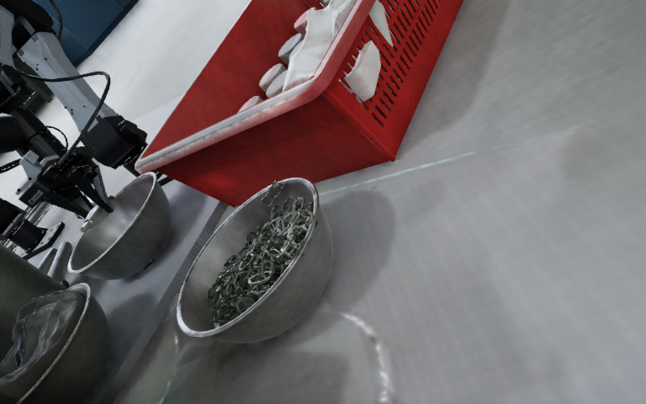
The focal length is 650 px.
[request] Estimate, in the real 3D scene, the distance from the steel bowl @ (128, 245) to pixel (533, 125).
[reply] 59.9 centimeters
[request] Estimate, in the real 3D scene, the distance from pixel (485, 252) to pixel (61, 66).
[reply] 91.5 centimeters
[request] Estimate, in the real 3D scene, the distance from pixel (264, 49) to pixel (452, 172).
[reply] 53.2 centimeters
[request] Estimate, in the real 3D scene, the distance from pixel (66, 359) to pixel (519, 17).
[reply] 66.8 centimeters
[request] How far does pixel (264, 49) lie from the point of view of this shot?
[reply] 106.5 centimeters
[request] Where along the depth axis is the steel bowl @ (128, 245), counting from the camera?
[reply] 93.4 centimeters
